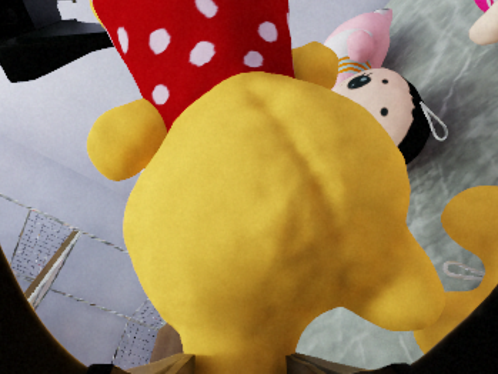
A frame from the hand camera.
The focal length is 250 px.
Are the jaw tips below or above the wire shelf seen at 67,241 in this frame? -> Below
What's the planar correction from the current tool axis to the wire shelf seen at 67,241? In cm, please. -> Left by 24.6 centimetres / down by 9.4 centimetres
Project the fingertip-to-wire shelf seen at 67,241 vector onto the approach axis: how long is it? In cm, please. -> Approx. 26.0 centimetres
